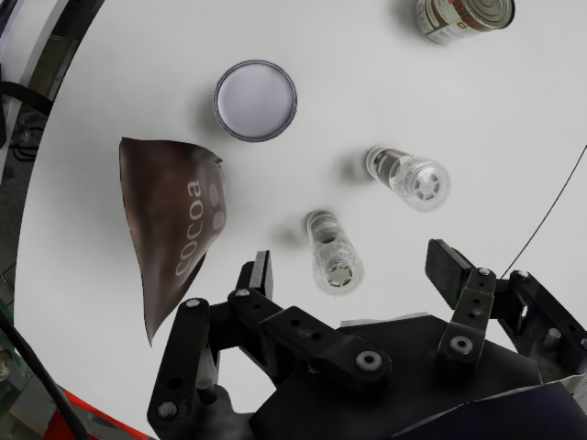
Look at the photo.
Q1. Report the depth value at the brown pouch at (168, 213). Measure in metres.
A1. Around 0.221 metres

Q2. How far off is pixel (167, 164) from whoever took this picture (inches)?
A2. Around 8.7 inches

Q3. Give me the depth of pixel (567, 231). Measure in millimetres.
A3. Around 413 millimetres

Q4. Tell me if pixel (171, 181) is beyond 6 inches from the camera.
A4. Yes

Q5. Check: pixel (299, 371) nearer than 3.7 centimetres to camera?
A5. No

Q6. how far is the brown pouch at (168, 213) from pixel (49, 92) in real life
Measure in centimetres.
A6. Around 68.7 centimetres

